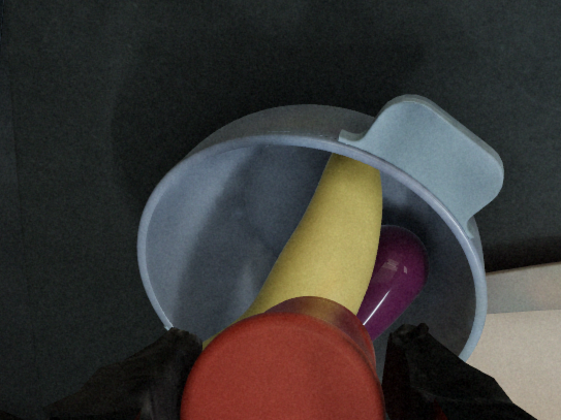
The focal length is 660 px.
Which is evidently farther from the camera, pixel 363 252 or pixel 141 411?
pixel 363 252

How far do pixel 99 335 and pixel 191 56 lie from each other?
0.582 ft

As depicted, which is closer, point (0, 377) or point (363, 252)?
point (363, 252)

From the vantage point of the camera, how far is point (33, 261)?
1.103ft

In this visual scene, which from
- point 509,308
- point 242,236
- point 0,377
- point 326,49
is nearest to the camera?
point 326,49

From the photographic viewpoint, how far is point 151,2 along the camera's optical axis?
23.7cm

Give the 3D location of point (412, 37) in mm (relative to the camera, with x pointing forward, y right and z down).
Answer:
(216, 44, -57)

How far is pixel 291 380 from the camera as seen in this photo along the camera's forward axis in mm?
100

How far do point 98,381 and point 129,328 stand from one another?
25.4 centimetres

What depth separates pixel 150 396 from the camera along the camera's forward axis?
9.4cm

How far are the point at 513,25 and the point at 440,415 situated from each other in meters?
0.153

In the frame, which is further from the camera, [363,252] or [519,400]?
[519,400]

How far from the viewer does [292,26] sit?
0.742ft

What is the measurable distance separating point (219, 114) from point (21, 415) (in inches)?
10.90

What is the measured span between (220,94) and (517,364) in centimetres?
16.8

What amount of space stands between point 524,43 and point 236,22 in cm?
9.8

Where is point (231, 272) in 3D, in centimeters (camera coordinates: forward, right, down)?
(27.5, -2.0, 2.6)

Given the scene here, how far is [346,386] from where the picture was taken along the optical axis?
0.324 feet

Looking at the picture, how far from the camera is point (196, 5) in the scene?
0.233m

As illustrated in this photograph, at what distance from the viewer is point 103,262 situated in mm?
322

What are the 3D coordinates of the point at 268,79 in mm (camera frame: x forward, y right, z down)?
(240, -4, -47)

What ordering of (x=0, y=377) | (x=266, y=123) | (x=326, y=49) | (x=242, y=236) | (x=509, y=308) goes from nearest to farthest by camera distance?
(x=266, y=123), (x=326, y=49), (x=509, y=308), (x=242, y=236), (x=0, y=377)

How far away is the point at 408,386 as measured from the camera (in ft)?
0.324
